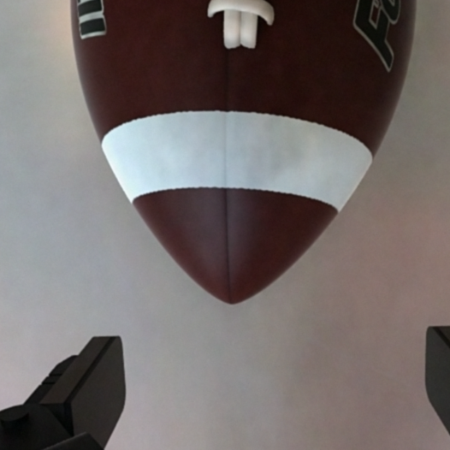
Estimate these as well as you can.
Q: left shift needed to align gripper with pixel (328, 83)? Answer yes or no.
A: No.
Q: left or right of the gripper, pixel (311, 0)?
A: Right.
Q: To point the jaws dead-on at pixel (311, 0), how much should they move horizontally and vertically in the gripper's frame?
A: 1.2 centimetres to the right, then 10.5 centimetres up.
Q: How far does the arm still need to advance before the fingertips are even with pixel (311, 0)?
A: About 2.8 centimetres.
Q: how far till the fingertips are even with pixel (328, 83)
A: About 3.1 centimetres.
